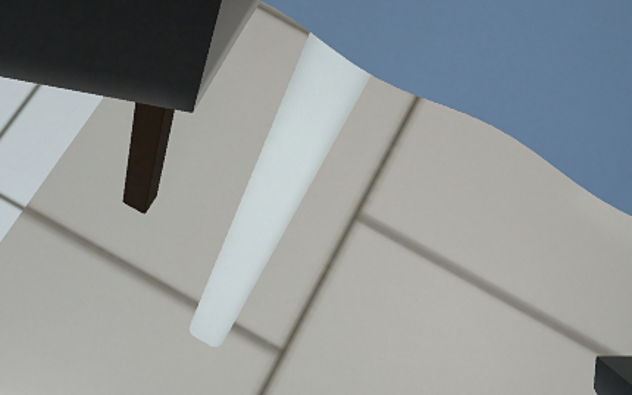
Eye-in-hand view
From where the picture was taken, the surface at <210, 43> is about 513 millimetres away.
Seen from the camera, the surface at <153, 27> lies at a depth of 503 millimetres.
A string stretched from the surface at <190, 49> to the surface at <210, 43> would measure 14 millimetres.
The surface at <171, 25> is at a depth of 500 millimetres.
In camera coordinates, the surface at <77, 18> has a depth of 500 millimetres.
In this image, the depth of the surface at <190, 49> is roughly 519 millimetres.
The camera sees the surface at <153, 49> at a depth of 521 millimetres.
